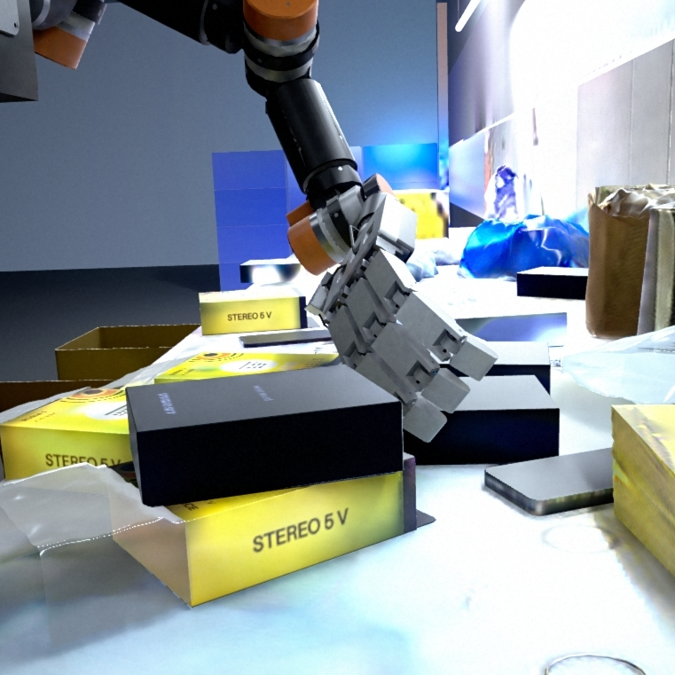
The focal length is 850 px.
depth gap the black box @ (573, 284) vs the point at (516, 549) - 107.4 cm.
far object the translucent bag @ (665, 355) vs the black phone @ (562, 473) - The translucent bag.
camera-to-point at (660, 566) distance - 54.2 cm.
viewer distance to the point at (102, 422) - 71.6 cm.
the point at (163, 9) camera depth - 104.5 cm.
range to the point at (363, 642) - 46.5 cm.
